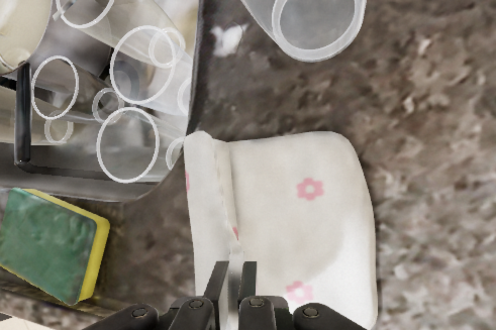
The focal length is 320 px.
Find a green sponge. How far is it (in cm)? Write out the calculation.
Position in the image: (32, 244)
Opposite edges: (33, 285), (67, 202)
Apparent size = sqrt((67 - 33)^2 + (285 - 202)^2) = 90 px
Actual size: about 8.0 cm
Depth = focal length * actual size / apparent size = 320 * 8.0 / 90 = 28.4 cm
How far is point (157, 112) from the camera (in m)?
0.47
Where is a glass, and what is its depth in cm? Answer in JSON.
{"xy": [137, 77], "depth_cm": 38.5}
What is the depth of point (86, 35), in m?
0.45
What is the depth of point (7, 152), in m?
0.55
